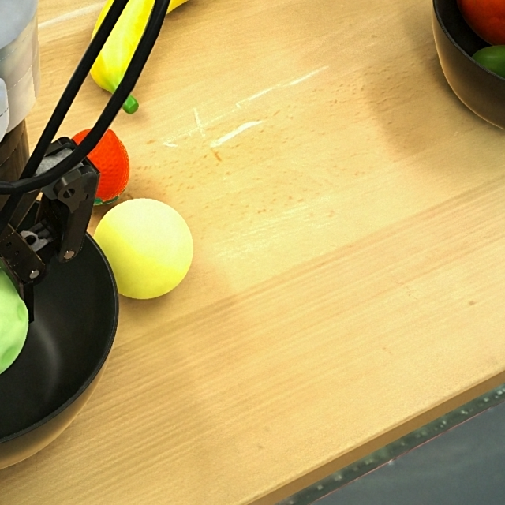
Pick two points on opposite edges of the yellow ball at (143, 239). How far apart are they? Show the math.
True span ≈ 5.8 cm
Edge pixels: (126, 201), (167, 291)
Span in the image = sqrt((167 - 126)^2 + (291 - 201)^2) = 99 px
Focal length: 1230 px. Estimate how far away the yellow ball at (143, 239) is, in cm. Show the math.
Depth = focal length * true span / span in the image = 1230 * 5.8 / 99 = 72.1 cm
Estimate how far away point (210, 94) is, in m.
0.848
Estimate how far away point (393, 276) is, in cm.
75.8
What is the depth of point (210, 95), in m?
0.847
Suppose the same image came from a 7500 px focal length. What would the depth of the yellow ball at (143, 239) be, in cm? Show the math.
Depth = focal length * true span / span in the image = 7500 * 5.8 / 99 = 439.4 cm
